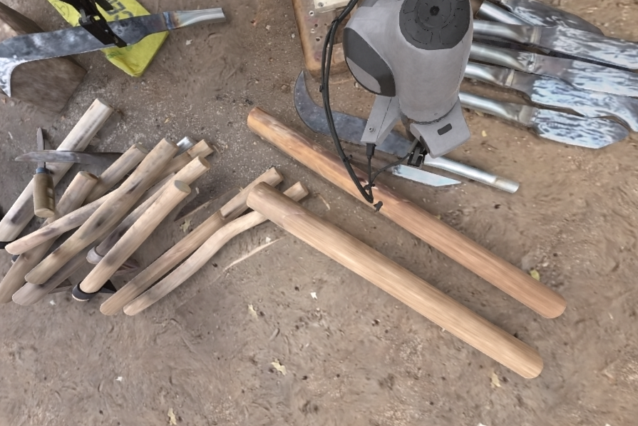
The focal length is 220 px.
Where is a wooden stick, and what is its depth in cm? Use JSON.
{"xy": [20, 245], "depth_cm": 58.0}
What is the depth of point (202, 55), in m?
0.66
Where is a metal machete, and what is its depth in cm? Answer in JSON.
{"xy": [20, 48], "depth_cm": 57.9}
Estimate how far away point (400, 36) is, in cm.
23.2
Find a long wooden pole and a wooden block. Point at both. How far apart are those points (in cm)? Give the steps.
Long wooden pole: at (287, 142), depth ≈ 54.9 cm
Wooden block: at (53, 80), depth ≈ 65.3 cm
Gap across the image ≈ 75.0 cm
Depth gap = 65.3 − 54.9 = 10.4 cm
Total distance = √(gap across the image² + depth gap²) = √(75.0² + 10.4²) = 75.7 cm
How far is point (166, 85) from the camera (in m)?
0.67
